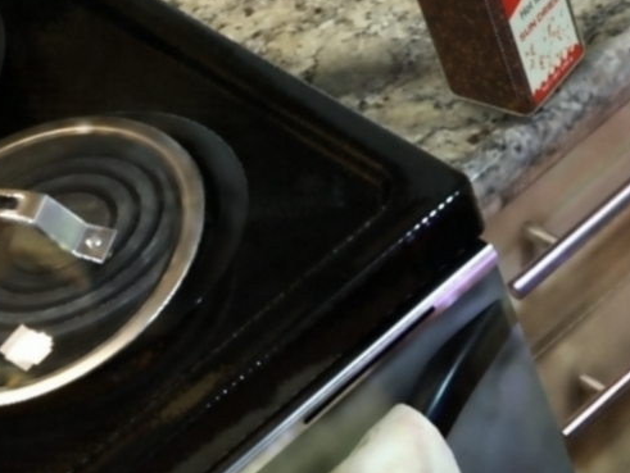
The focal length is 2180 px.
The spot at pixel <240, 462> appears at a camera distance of 97.4 cm.
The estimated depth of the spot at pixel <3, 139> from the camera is 109.7 cm.
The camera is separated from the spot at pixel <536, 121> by 110.8 cm.
